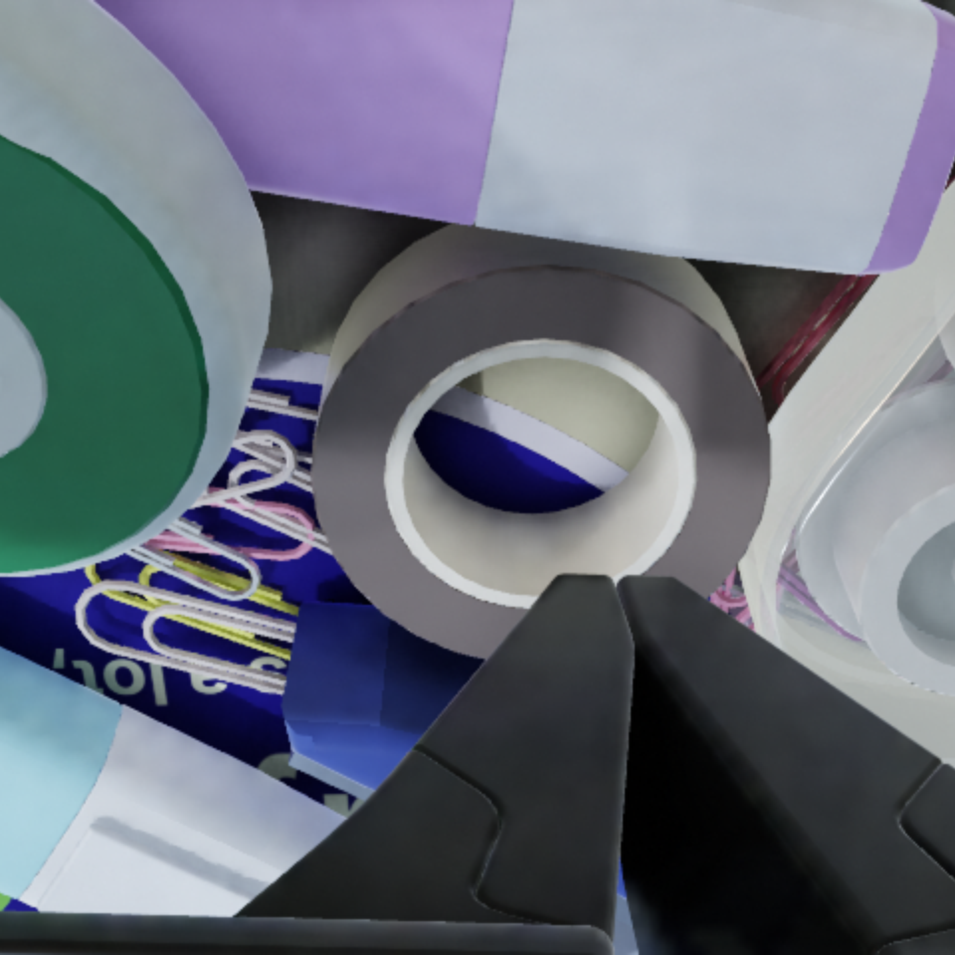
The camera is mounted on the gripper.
- Lateral shift needed to align the end effector with the paper clips located at (170, 562), in millimetres? Use a full sentence.
- Lining my fingers up with the paper clips located at (170, 562) takes a sideways move of 40 millimeters to the left.
- Lateral shift needed to align the end effector with the surface at (888, 239), in millimetres? Use a full sentence.
- Lining my fingers up with the surface at (888, 239) takes a sideways move of 23 millimeters to the right.
- Lateral shift needed to align the end effector with the surface at (681, 52), in millimetres? Use a full sentence.
- Lining my fingers up with the surface at (681, 52) takes a sideways move of 6 millimeters to the right.
- Lateral shift needed to align the end effector with the surface at (166, 751), in millimetres? Use a full sentence.
- Lining my fingers up with the surface at (166, 751) takes a sideways move of 42 millimeters to the left.
- how far forward must the claw go to be level with the paper clips located at (170, 562)
Answer in millimetres. Use a full sentence.
- For the fingertips to be even with the paper clips located at (170, 562), the arm must advance 40 millimeters.
- Up or down from the gripper's aim in the wrist cam: how far to the surface at (888, 239), in millimetres? Use a full sentence.
- The end-effector-frame vertical offset from the gripper line to the surface at (888, 239) comes out to 25 millimeters up.
- By how much should the gripper move forward to bring its tips level with the surface at (681, 52), in millimetres? Use a full sentence.
- The forward distance from the fingertips along the tool axis to the surface at (681, 52) is 20 millimeters.
